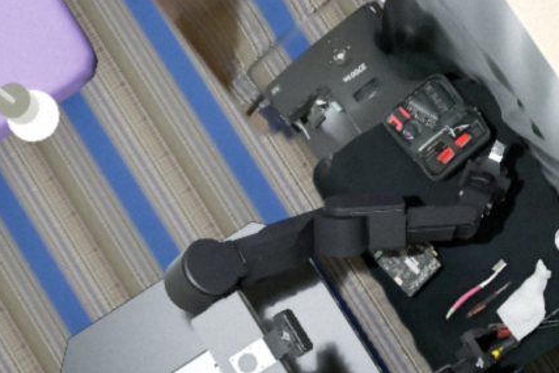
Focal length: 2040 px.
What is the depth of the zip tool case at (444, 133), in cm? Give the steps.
Real span ≈ 20.1 cm
Edges: (409, 94), (467, 159)
Span in pixels = √((467 - 409)² + (159 - 94)²) = 87 px
Distance from the camera = focal length × real span / span in pixels = 2040 × 20.1 / 87 = 471.3 cm
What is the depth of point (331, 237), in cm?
422.7
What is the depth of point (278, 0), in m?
4.86
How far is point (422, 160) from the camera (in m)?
4.48
